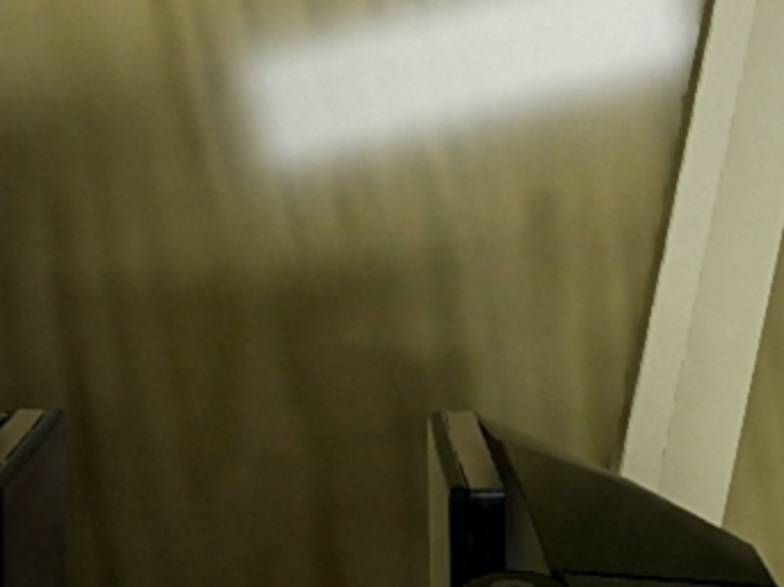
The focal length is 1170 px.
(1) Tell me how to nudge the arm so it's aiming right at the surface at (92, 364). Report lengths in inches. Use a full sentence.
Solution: The in-plane displacement between the gripper axis and the surface at (92, 364) amounts to 0.8in to the left and 0.4in up.
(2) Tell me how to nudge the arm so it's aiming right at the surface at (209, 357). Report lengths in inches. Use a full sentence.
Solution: The in-plane displacement between the gripper axis and the surface at (209, 357) amounts to 0.3in to the left and 0.4in up.
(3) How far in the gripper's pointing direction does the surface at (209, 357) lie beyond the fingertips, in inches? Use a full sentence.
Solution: The forward distance from the fingertips along the gripper's pointing direction to the surface at (209, 357) is 1.2in.
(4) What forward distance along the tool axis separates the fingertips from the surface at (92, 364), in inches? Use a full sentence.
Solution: The axial distance from the jaws to the surface at (92, 364) is 1.2in.
